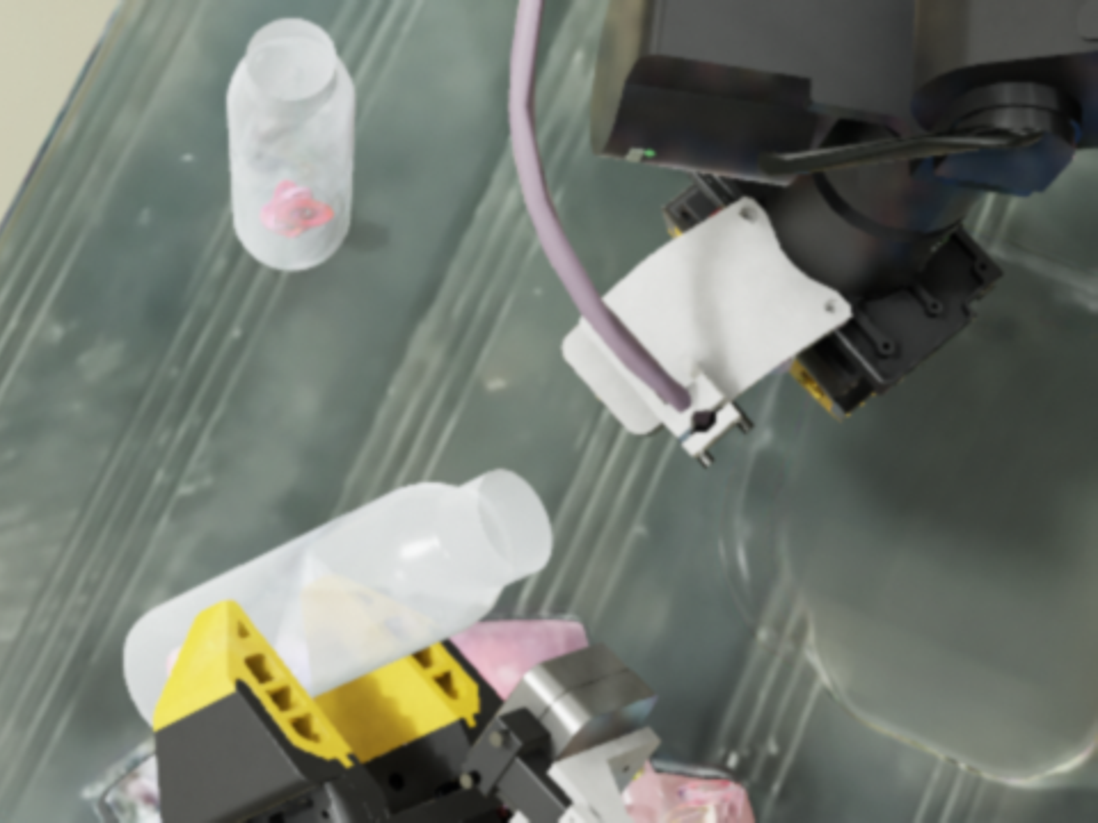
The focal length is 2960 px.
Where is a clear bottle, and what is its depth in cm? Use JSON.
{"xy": [424, 570], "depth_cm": 83.1}
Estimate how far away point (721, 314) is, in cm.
93.7
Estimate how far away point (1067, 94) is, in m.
0.79
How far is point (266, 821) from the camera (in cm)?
84.6
